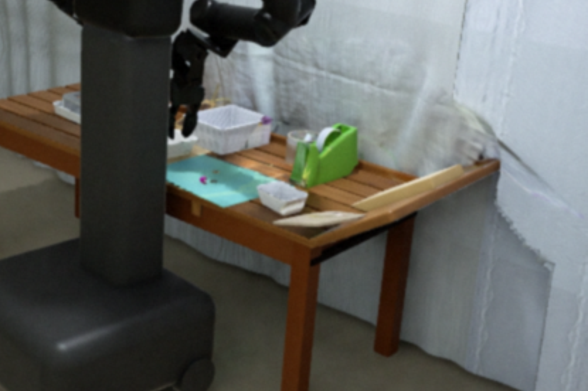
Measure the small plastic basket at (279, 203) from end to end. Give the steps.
True size ≈ 11.4 cm
Edges: (257, 185), (302, 208)
Apparent size = √((302 − 257)² + (208 − 185)²) = 51 px
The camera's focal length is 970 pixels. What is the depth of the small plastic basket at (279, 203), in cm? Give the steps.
Depth = focal length × true size ÷ apparent size = 970 × 11.4 ÷ 51 = 216.8 cm
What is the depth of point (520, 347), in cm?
228.4
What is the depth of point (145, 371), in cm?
208.0
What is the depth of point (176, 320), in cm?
210.7
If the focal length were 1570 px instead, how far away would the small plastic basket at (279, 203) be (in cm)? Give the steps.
Depth = focal length × true size ÷ apparent size = 1570 × 11.4 ÷ 51 = 350.9 cm
